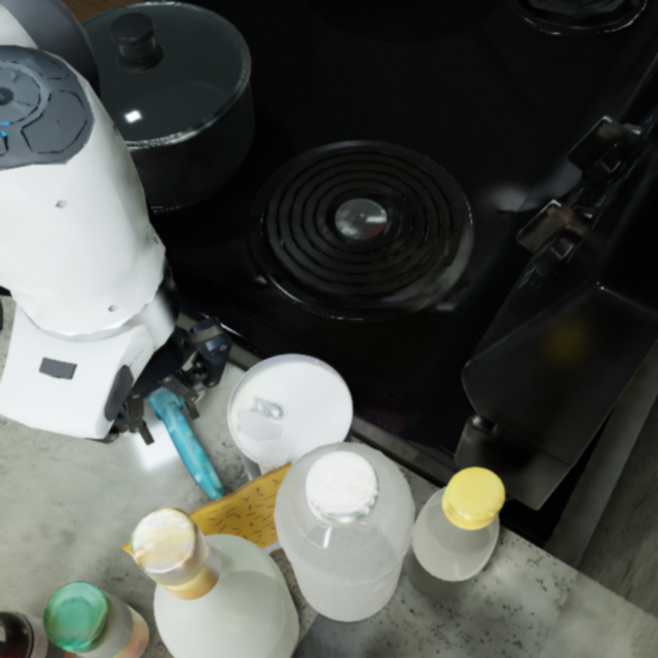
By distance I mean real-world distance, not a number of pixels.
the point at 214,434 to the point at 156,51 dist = 0.343m
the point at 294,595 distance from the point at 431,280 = 0.305m
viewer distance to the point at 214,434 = 0.643m
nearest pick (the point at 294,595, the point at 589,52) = The point at 294,595
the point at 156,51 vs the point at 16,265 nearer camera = The point at 16,265
